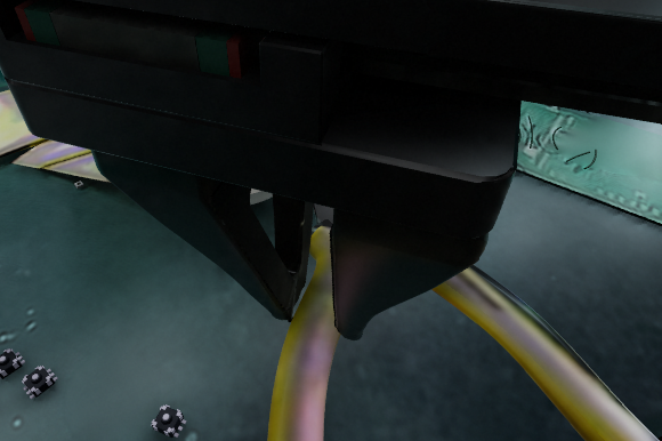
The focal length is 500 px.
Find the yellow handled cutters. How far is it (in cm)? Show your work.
Position in the image: (495, 317)
Endpoints: (533, 380), (568, 344)
Size in the image = sqrt((568 - 533)^2 + (380 - 344)^2) = 50 px
Real size: about 1.3 cm
Distance from the camera = focal length * real size / size in the image = 500 * 1.3 / 50 = 13.0 cm
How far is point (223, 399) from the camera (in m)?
0.177
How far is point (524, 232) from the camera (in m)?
0.232
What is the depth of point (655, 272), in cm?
21.5
